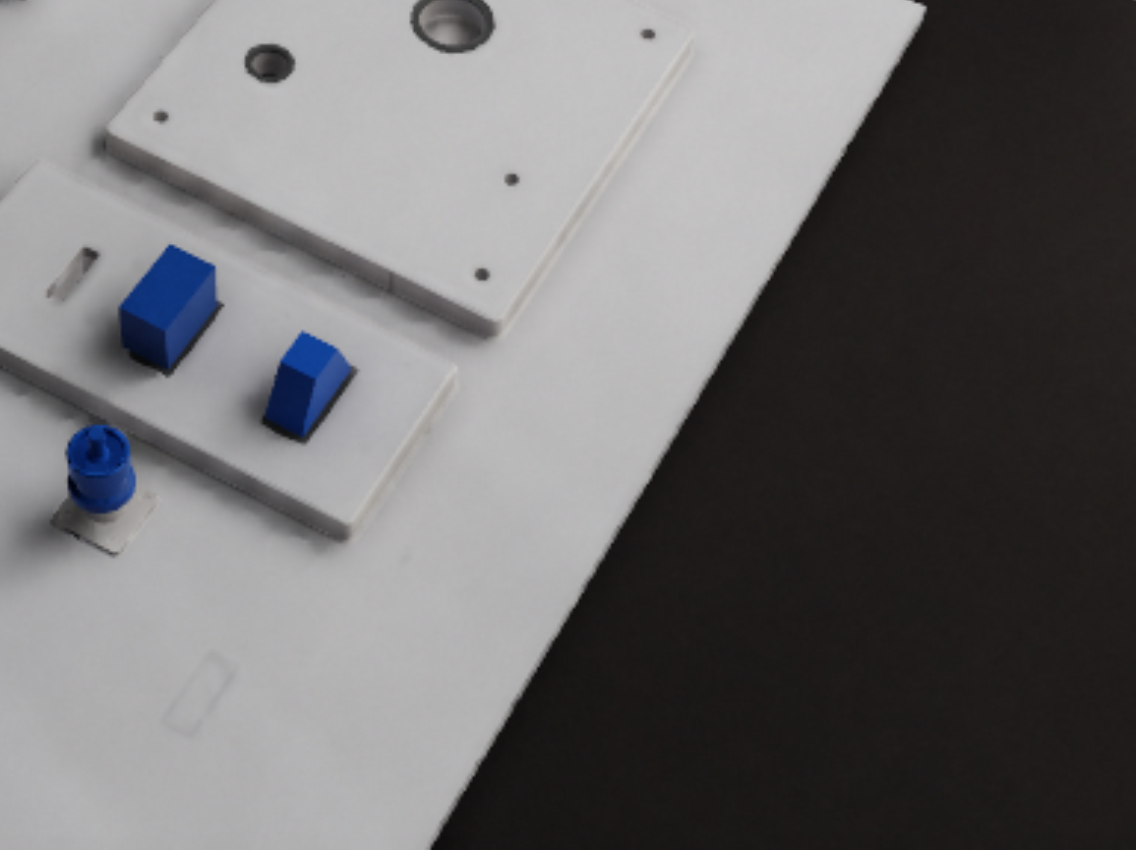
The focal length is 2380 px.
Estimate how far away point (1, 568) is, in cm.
52.1
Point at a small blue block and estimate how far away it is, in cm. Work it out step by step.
Pixel: (296, 405)
Endpoints: (275, 424), (328, 345)
Size in pixels = √((328 − 275)² + (424 − 345)²) = 95 px
Physical size ≈ 2.2 cm
Distance from the camera = focal length × physical size ÷ size in pixels = 2380 × 2.2 ÷ 95 = 55.1 cm
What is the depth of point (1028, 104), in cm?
64.5
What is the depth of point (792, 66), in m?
0.634
